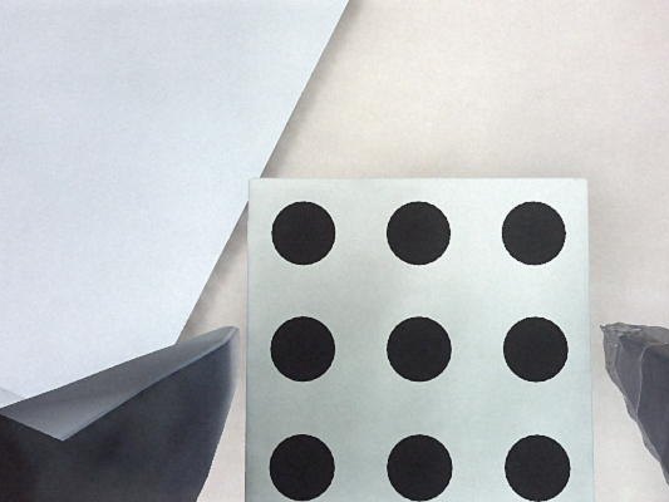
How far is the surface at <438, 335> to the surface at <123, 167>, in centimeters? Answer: Around 10.0 centimeters.
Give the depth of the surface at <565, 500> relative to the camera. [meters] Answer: Around 0.084 meters.
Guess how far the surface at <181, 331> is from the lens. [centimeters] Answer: Around 14.1 centimeters.
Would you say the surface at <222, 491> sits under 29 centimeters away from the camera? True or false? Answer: True.
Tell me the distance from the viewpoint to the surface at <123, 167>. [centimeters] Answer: Around 14.4 centimeters.
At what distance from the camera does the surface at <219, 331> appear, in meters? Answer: Around 0.103 meters.
